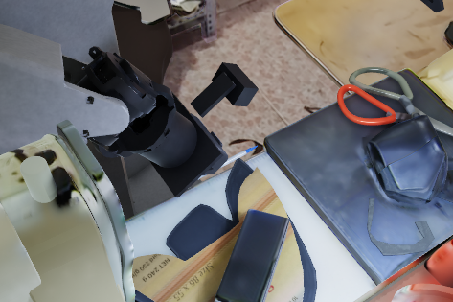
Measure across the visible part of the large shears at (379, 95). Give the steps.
Actual size ≈ 11.1 cm
Opposite edges: (338, 102), (410, 90)
Size in pixels = sqrt((410 - 338)^2 + (102 - 90)^2) = 73 px
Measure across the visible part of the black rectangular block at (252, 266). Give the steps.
Actual size ≈ 5.4 cm
Opposite edges: (228, 259), (273, 273)
Size in pixels = sqrt((273 - 228)^2 + (273 - 259)^2) = 47 px
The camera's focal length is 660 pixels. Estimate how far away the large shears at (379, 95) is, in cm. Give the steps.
Distance from the camera = focal length * actual size / size in pixels = 660 * 11.1 / 73 = 100.4 cm
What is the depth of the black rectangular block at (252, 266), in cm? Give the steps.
Distance from the camera = focal length * actual size / size in pixels = 660 * 5.4 / 47 = 75.8 cm
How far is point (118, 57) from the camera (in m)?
0.60
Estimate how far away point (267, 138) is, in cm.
90.9
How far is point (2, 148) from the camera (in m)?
0.53
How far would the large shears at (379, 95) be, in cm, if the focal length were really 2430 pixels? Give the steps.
Distance from the camera = focal length * actual size / size in pixels = 2430 * 11.1 / 73 = 369.5 cm
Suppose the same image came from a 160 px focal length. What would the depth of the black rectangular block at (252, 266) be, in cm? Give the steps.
Distance from the camera = focal length * actual size / size in pixels = 160 * 5.4 / 47 = 18.4 cm
